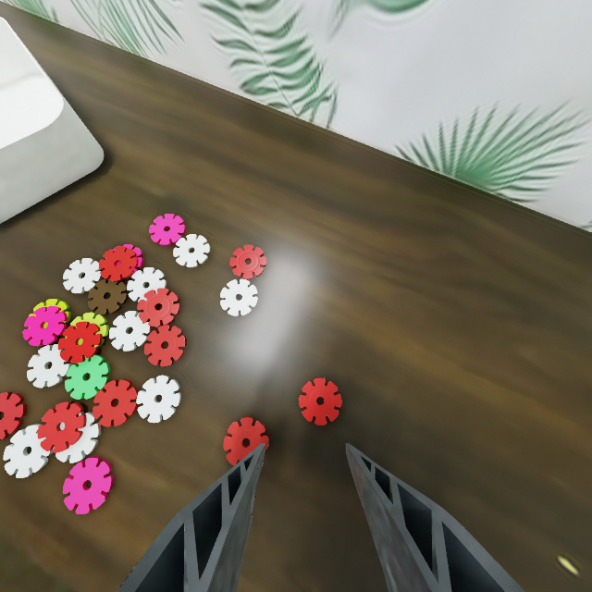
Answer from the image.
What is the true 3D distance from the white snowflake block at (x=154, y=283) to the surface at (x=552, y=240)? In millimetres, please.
363 millimetres.
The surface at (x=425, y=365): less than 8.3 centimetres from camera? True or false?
False.
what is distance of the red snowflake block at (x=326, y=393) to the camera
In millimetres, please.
137 millimetres.
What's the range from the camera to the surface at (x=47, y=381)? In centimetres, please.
14.0 centimetres.
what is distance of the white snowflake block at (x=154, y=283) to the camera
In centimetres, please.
15.5 centimetres.
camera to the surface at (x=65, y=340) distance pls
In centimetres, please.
14.2 centimetres.
